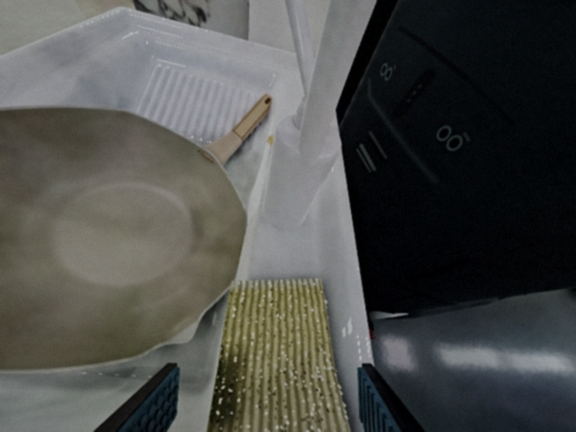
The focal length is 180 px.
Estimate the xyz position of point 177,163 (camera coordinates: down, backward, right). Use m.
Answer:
(-0.093, -0.326, -0.196)

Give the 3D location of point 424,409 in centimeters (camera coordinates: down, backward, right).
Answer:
(56.7, -53.6, 39.9)

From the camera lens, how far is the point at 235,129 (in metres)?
0.362

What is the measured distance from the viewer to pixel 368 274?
0.497m

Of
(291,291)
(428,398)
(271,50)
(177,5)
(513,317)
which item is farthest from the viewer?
(513,317)

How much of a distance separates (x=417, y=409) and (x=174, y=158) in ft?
2.961

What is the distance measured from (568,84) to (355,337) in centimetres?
31.5

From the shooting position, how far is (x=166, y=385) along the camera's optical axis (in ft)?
0.261

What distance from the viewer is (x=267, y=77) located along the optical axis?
43.2 cm

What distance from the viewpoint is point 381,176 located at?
1.334ft

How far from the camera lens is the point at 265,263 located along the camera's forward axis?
0.607ft

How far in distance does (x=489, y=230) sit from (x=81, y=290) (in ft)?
1.839

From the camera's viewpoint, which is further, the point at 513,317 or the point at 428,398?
the point at 513,317

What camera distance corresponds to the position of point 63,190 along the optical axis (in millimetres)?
250

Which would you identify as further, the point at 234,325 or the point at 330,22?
the point at 234,325

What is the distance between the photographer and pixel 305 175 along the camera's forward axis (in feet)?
0.446

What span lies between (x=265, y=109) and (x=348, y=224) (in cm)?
33.5

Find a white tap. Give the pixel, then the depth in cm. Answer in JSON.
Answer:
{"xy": [298, 175], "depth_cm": 13.7}
